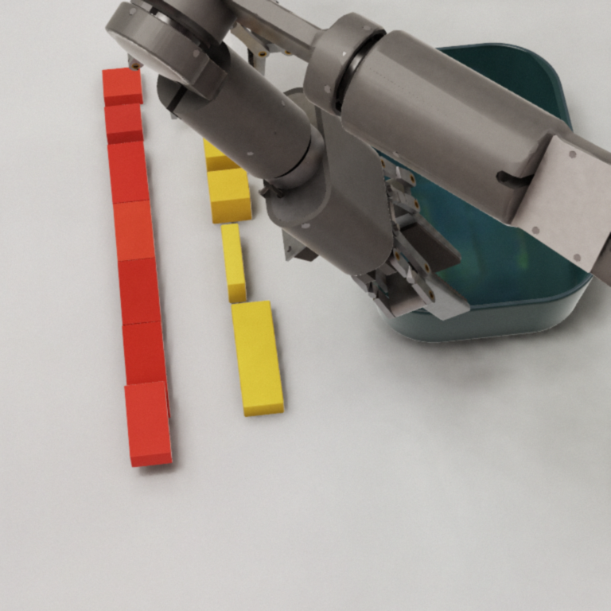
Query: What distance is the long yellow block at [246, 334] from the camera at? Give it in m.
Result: approx. 1.49 m
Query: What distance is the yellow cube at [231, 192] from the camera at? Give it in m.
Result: approx. 1.56 m
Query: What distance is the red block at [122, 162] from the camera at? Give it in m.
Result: approx. 1.59 m
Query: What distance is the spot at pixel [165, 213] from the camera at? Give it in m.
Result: approx. 1.58 m
